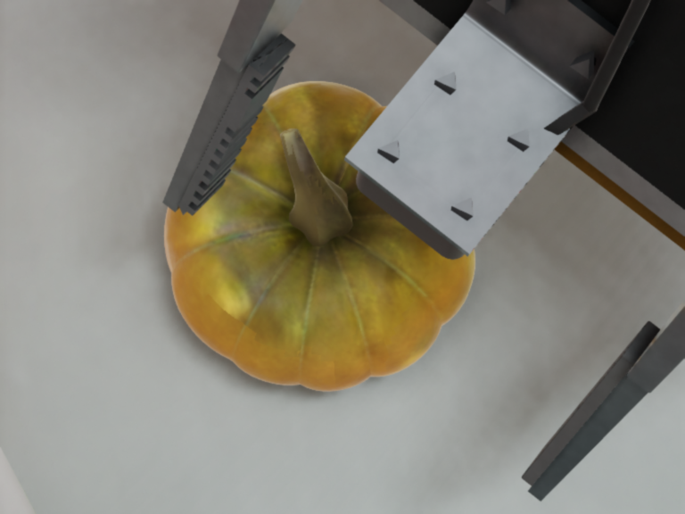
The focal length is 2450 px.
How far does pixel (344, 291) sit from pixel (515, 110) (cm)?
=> That's roughly 18.0 cm.
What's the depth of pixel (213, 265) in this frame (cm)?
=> Around 60.1 cm.
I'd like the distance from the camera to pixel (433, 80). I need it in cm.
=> Pixel (433, 80) sits about 42.4 cm away.
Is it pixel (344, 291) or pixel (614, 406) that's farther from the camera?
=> My answer is pixel (344, 291).
